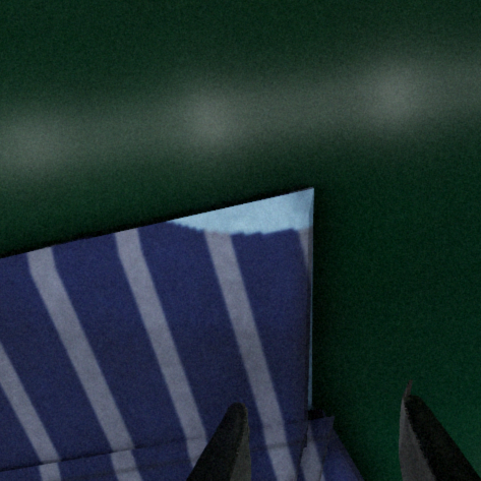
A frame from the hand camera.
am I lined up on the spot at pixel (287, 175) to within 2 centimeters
no

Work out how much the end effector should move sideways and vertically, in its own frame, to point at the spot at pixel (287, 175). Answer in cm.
left 1 centimeter / up 4 centimeters

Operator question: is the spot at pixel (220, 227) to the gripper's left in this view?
yes

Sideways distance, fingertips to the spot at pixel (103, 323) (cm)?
left 7 centimeters

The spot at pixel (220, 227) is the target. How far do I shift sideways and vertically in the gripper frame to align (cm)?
left 3 centimeters / up 3 centimeters

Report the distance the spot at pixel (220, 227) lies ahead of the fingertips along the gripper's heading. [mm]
38 millimeters

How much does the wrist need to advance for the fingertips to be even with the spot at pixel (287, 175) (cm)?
5 centimeters

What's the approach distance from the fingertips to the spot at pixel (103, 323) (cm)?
3 centimeters

